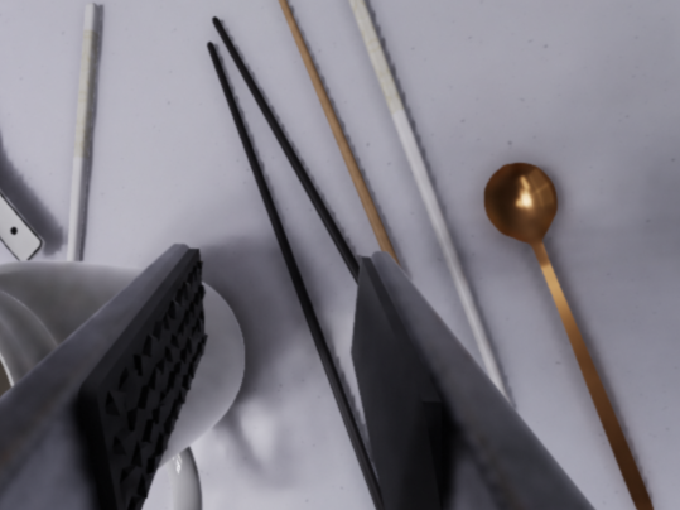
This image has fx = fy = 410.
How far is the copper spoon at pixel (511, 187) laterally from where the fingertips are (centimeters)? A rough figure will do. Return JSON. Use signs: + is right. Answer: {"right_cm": 9}
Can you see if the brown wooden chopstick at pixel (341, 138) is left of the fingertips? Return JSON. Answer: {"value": false}
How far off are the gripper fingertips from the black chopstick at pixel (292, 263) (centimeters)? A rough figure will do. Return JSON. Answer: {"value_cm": 9}
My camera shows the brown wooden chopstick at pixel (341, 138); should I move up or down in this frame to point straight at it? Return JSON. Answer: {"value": "up"}
